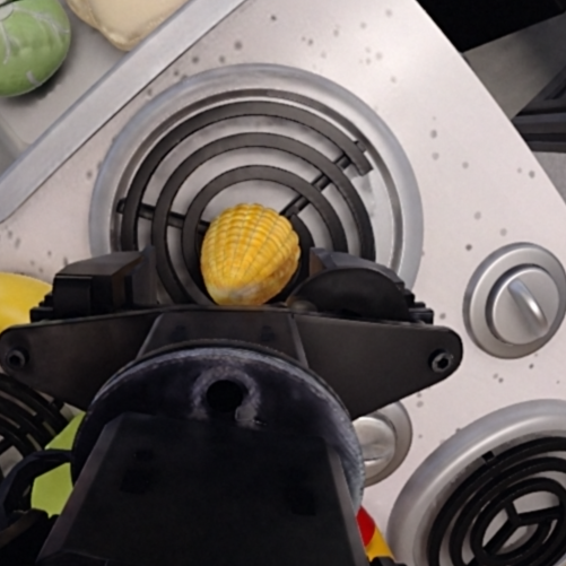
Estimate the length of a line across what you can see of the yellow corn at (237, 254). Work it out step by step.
Physical span ≈ 3.6 cm
Edge pixels: (202, 254), (299, 254)
Span in the image = 299 - 202 = 97 px
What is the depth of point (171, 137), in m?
0.203
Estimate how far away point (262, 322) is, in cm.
10.3
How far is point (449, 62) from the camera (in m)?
0.218
